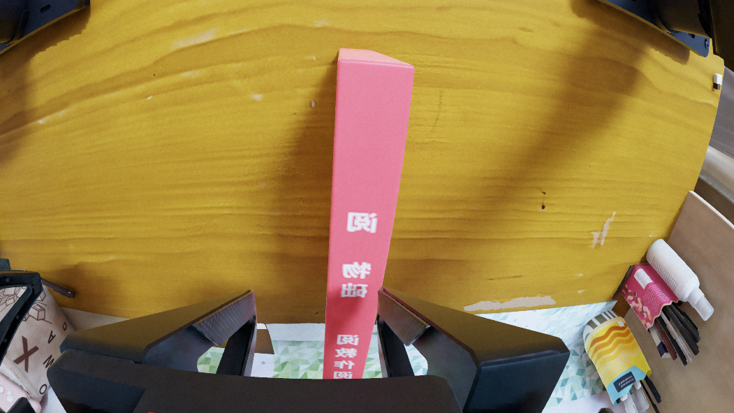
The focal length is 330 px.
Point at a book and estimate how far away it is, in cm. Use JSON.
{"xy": [355, 216], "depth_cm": 12.4}
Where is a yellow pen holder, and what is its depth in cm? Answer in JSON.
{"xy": [623, 370], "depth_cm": 30.0}
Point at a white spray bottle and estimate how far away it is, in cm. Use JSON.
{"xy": [686, 277], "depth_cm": 23.5}
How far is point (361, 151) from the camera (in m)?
0.109
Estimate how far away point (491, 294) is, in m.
0.360
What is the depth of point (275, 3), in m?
0.201
